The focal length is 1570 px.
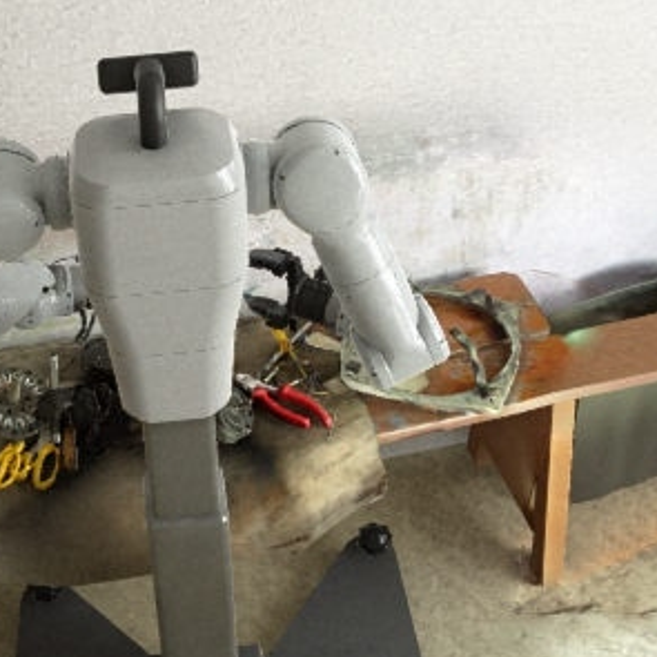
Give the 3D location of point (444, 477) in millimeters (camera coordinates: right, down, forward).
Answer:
(230, 300, 3186)

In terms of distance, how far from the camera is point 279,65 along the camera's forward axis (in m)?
2.56

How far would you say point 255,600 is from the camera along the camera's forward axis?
2.95 meters

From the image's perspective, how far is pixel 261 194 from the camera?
1.92 m

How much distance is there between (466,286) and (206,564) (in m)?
0.84

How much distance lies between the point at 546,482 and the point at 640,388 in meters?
0.27

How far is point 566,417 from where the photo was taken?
2.75m

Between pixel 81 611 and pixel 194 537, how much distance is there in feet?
2.20

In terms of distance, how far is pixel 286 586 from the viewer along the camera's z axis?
2971 millimetres

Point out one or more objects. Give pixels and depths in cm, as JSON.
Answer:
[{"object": "slotted metal disc", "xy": [23, 410], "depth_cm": 260.5}]

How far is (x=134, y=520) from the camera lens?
251.4 centimetres

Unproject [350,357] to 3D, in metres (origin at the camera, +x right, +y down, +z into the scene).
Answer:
(0.037, 0.050, 2.701)

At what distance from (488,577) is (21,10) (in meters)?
1.38

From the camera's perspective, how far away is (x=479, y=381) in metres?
2.66

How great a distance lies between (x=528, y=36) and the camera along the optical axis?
8.720 ft
